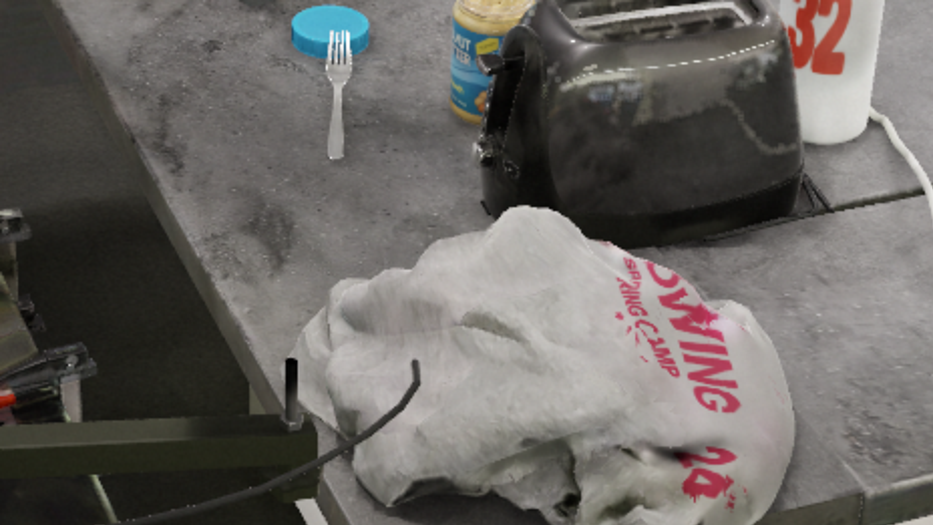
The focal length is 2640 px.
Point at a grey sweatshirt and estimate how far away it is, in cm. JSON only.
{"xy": [515, 330], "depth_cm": 186.4}
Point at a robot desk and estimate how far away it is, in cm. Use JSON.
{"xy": [61, 453], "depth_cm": 130.7}
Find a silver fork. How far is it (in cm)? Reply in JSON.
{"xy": [338, 79], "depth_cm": 242.3}
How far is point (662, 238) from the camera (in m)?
2.21
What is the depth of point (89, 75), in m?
2.44
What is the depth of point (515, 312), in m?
1.87
